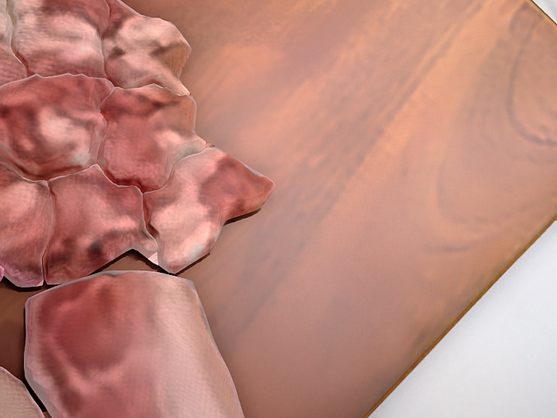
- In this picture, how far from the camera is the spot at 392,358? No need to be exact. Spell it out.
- Twenty-nine centimetres
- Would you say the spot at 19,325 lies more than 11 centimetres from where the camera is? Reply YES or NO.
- YES
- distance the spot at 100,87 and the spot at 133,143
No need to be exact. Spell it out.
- Two centimetres
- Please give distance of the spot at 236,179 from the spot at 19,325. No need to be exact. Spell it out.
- Eight centimetres
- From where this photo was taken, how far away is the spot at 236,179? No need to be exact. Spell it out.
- Twenty-eight centimetres
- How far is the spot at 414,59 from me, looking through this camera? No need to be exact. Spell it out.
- Thirty-two centimetres
